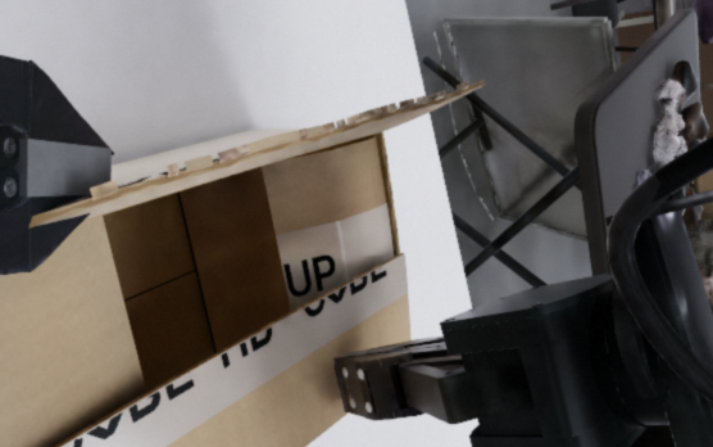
**Question:** How much deeper does the surface at x=639, y=62 sit in the image than the surface at x=417, y=68 (centimeters)? Just the number.
**Answer:** 65.9

**Question:** Along the viewing direction, how far away is the surface at x=48, y=135 (centimeters)? Just the number.
**Answer:** 12.8

**Question:** Report the depth value at the surface at x=680, y=80. Measure in centimeters. Just the number.
**Answer:** 124.9

**Question:** Can you tell how far the surface at x=475, y=385 is from the camera (centimeters)? Just the number.
**Answer:** 20.4

**Question:** what is distance of the surface at x=611, y=220 to the camera
Measure in centimeters. Just the number.
**Answer:** 18.5

**Question:** Checking: how far is the surface at x=417, y=68 from the surface at x=639, y=62 (centimeters)? Just the number.
**Answer:** 84.2

